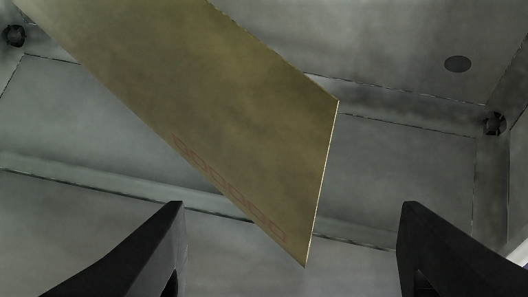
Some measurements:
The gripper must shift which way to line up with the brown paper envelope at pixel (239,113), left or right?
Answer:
left
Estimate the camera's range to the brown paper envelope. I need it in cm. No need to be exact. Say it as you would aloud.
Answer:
sixteen centimetres
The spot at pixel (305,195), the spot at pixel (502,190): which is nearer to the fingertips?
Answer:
the spot at pixel (305,195)
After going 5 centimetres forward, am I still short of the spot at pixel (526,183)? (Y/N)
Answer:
Y
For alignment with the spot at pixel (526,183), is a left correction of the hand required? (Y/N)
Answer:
N
